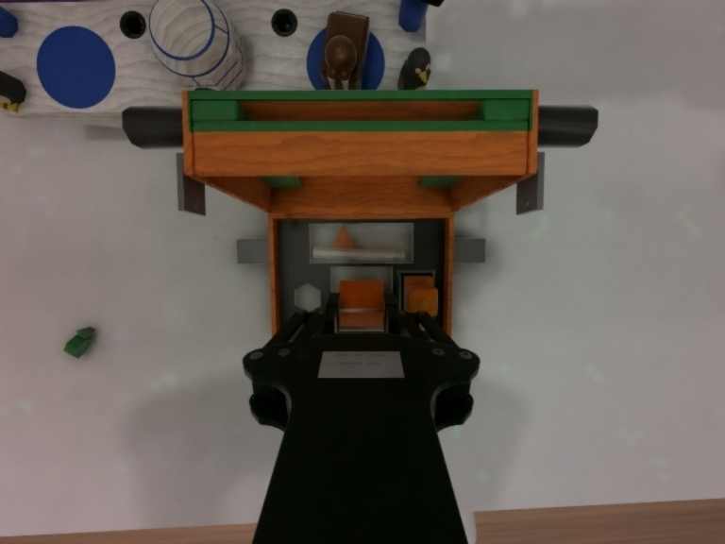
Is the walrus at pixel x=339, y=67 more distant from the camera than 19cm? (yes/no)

no

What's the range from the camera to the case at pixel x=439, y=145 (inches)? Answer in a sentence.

From the viewpoint of this photo, the case at pixel x=439, y=145 is 3.9in away.

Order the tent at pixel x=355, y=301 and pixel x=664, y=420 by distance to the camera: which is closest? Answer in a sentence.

Of the tent at pixel x=355, y=301 and pixel x=664, y=420, the lower depth value goes to the tent at pixel x=355, y=301.

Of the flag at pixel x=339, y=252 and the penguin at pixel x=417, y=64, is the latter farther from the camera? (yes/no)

no

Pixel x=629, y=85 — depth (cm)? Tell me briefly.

Looking through the camera, pixel x=629, y=85 is about 20.0cm away.

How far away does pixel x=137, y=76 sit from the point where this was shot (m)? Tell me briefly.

In camera coordinates, pixel x=137, y=76 has a depth of 0.158m.

